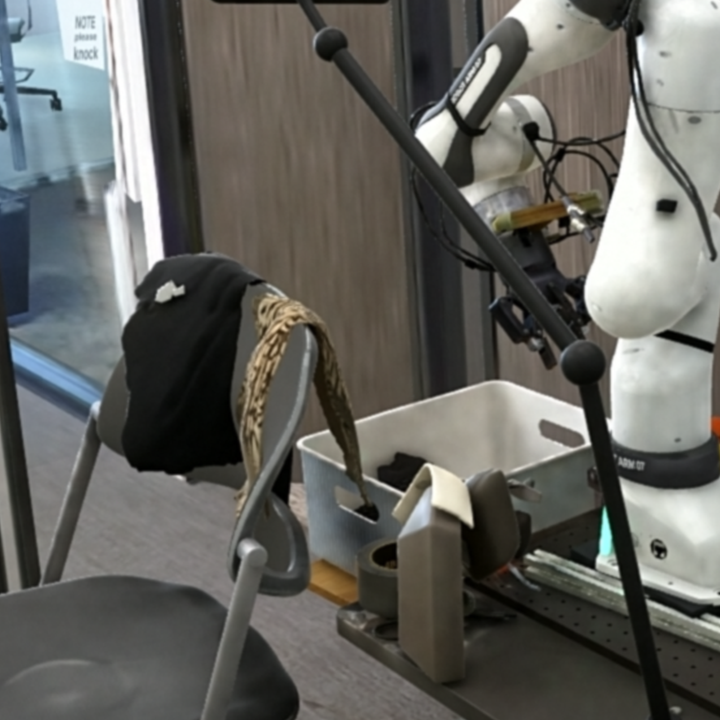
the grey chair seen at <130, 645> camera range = 2.29 m
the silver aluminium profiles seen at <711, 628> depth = 1.98 m
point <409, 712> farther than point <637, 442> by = 1.48 m
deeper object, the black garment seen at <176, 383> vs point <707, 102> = the black garment seen at <176, 383>
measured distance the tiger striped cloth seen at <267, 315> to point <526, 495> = 0.36 m
